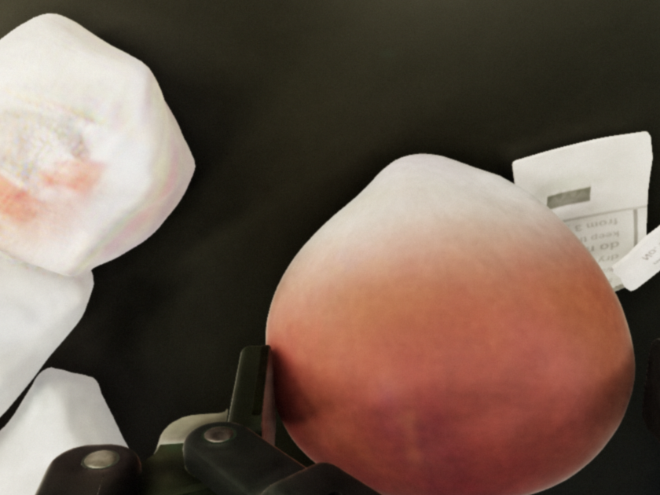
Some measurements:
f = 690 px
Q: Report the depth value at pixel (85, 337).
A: Roughly 20.4 centimetres
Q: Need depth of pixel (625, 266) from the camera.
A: Roughly 16.5 centimetres
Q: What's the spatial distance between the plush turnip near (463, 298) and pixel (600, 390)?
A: Roughly 3.3 centimetres
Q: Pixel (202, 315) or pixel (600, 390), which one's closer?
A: Pixel (600, 390)
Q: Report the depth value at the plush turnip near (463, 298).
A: Roughly 13.7 centimetres
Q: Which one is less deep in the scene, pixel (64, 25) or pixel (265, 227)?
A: Pixel (64, 25)
